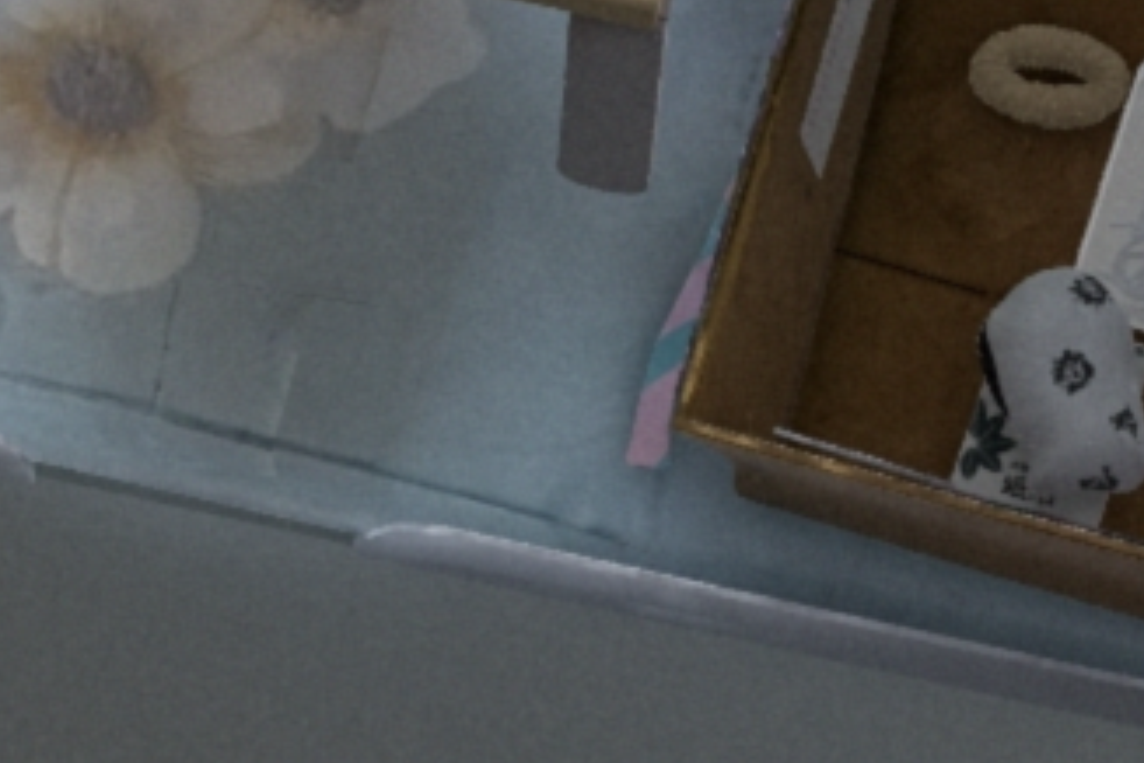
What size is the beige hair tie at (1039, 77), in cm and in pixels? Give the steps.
Real span ~ 4.8 cm
Edge pixels: (969, 77), (1129, 77)
Span in the image = 1129 - 969 = 160 px
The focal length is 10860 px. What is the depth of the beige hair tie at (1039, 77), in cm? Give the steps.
Depth = focal length * real span / span in the image = 10860 * 4.8 / 160 = 325.8 cm
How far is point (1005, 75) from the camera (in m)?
3.280
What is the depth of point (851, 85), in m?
3.260
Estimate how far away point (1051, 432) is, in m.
3.216
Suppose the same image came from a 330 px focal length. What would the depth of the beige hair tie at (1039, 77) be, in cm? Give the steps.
Depth = focal length * real span / span in the image = 330 * 4.8 / 160 = 9.9 cm
